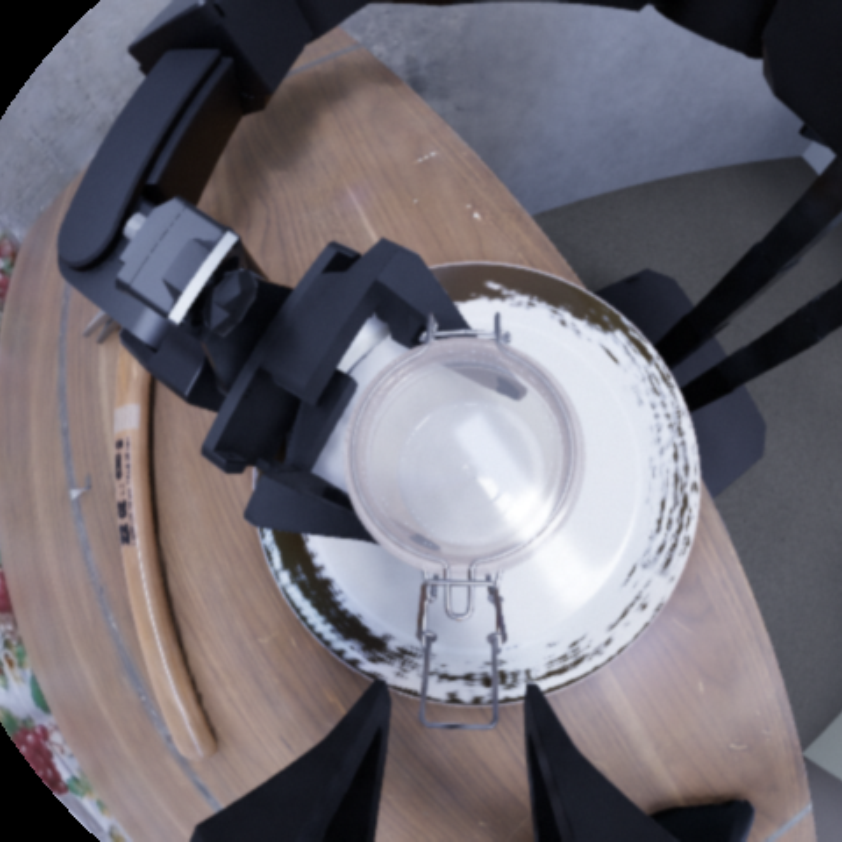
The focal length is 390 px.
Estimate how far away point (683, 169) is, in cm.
131.7
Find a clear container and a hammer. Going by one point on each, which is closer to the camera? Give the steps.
Clear container: at (495, 435), depth ≈ 11.4 cm
Hammer: at (149, 600), depth ≈ 17.9 cm
Compare the depths: 11.4 < 17.9
Closer: clear container
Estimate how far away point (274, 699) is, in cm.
19.0
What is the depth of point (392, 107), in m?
0.297
